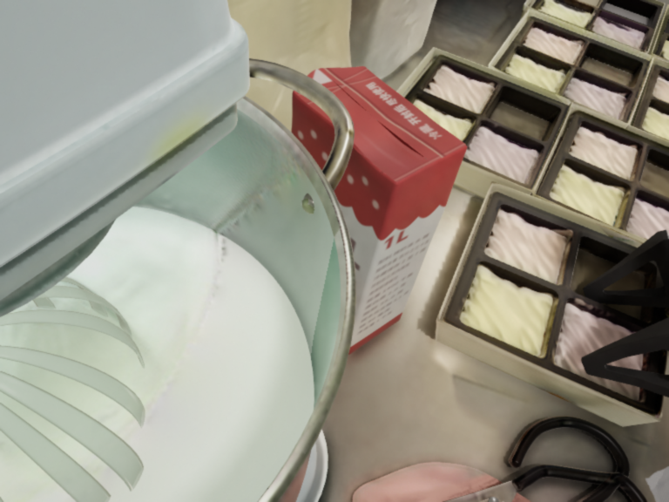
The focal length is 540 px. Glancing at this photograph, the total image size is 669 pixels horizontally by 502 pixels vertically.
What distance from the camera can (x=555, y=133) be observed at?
0.60 m

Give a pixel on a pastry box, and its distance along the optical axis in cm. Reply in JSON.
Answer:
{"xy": [543, 61], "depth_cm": 70.1}

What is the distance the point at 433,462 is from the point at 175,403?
0.728 feet

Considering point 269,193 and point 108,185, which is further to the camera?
point 269,193

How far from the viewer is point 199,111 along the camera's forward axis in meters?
0.13

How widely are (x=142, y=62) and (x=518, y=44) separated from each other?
0.70 meters

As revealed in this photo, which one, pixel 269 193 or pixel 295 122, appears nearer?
pixel 269 193

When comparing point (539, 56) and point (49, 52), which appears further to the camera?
point (539, 56)

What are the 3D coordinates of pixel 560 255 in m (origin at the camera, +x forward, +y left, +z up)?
(0.499, -0.208, -0.004)

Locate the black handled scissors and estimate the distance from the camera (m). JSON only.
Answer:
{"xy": [602, 491], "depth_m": 0.387}

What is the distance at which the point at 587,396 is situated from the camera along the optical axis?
41.7 centimetres

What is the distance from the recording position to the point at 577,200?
21.61 inches

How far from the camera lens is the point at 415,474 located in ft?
1.26

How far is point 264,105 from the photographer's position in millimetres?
493

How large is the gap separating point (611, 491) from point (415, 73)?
467 millimetres

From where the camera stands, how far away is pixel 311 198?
0.715 feet

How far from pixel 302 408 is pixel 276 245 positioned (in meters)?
0.08

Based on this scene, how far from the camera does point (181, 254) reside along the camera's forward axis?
0.30 meters

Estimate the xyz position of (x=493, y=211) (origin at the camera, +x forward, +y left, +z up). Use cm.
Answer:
(51.5, -15.1, 3.8)

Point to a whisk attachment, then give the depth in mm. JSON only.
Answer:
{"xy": [59, 416], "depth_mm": 183}
